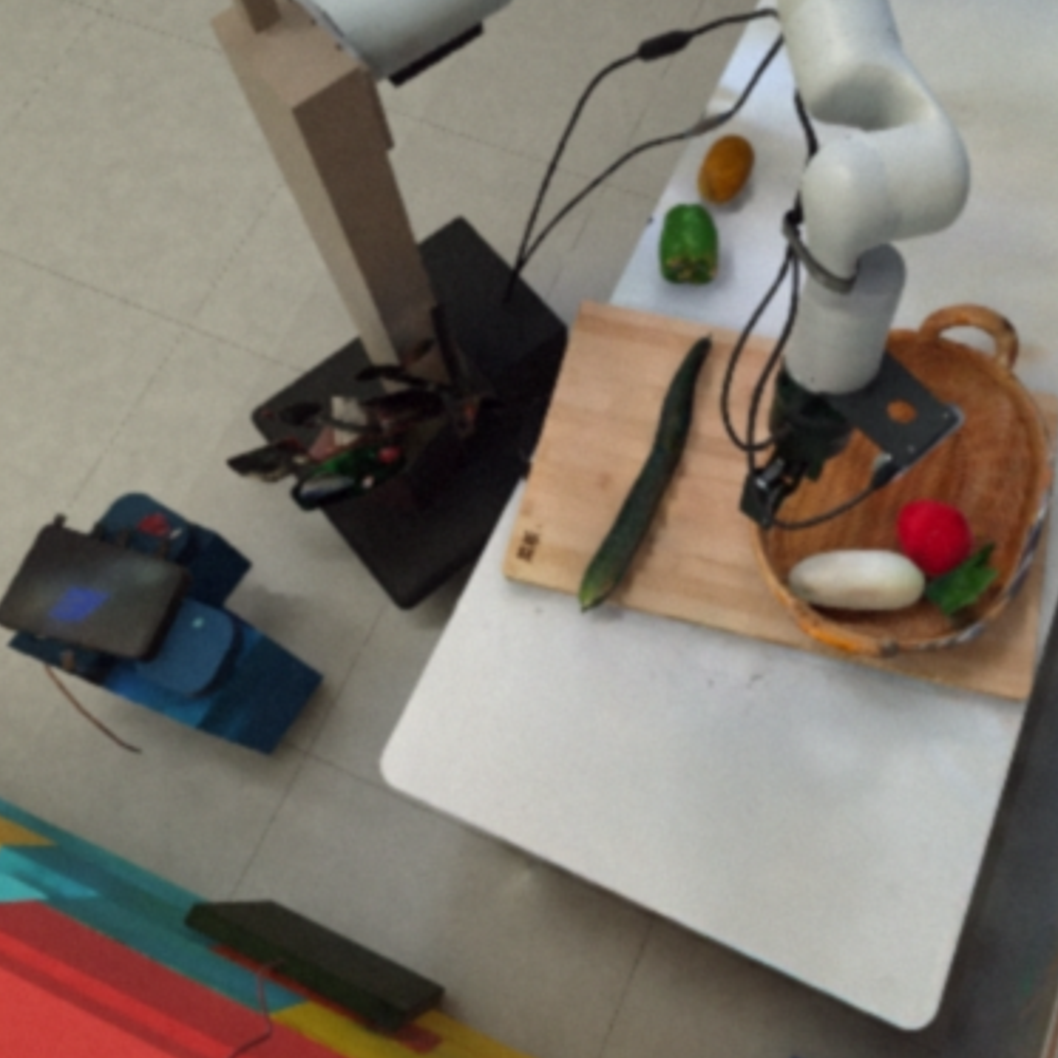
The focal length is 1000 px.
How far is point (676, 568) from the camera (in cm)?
109.1
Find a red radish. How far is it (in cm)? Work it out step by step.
Location: (931, 543)
Edge pixels: (920, 499), (976, 598)
Apparent size = sqrt((976 - 920)**2 + (598 - 499)**2) = 114 px
True size ~ 12.1 cm
Depth = focal length * true size / apparent size = 1000 * 12.1 / 114 = 106.1 cm
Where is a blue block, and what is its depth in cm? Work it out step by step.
Location: (202, 679)
Edge pixels: (173, 718), (227, 615)
Apparent size = sqrt((227 - 173)**2 + (718 - 615)**2) = 116 px
True size ~ 15.5 cm
Depth = focal length * true size / apparent size = 1000 * 15.5 / 116 = 133.6 cm
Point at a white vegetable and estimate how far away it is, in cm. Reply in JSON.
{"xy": [852, 588], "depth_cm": 101.2}
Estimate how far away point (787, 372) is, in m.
0.803
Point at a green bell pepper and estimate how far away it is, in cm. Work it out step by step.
Location: (687, 259)
Edge pixels: (689, 204), (689, 282)
Apparent size = 282 - 204 = 78 px
True size ~ 9.5 cm
Depth = focal length * true size / apparent size = 1000 * 9.5 / 78 = 121.8 cm
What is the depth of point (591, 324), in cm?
120.1
